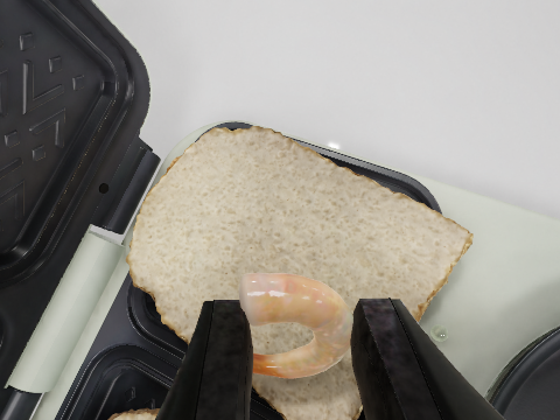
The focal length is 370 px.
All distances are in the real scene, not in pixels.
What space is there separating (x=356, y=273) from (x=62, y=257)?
0.439 feet

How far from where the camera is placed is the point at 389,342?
3.75 inches

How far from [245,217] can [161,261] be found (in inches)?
1.71

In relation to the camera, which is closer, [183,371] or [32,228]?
[183,371]

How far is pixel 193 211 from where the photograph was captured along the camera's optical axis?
17.1 cm

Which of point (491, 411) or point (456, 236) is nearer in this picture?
point (491, 411)

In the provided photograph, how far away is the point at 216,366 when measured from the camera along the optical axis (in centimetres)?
8.8

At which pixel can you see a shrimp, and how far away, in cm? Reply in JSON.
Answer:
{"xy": [274, 306], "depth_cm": 10.4}

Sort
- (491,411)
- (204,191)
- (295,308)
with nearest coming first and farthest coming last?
(491,411) → (295,308) → (204,191)

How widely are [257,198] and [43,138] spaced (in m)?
0.094

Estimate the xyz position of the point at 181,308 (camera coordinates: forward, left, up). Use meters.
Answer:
(0.159, 0.043, -0.043)

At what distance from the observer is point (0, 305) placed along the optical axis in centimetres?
14.7

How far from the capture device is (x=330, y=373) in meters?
0.145

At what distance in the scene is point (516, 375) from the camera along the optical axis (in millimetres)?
134

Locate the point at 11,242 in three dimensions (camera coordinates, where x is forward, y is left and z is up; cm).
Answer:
(15.0, 11.5, -1.4)

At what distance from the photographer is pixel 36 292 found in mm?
160

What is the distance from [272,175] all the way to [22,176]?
4.17 inches

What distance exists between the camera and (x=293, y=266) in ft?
0.517
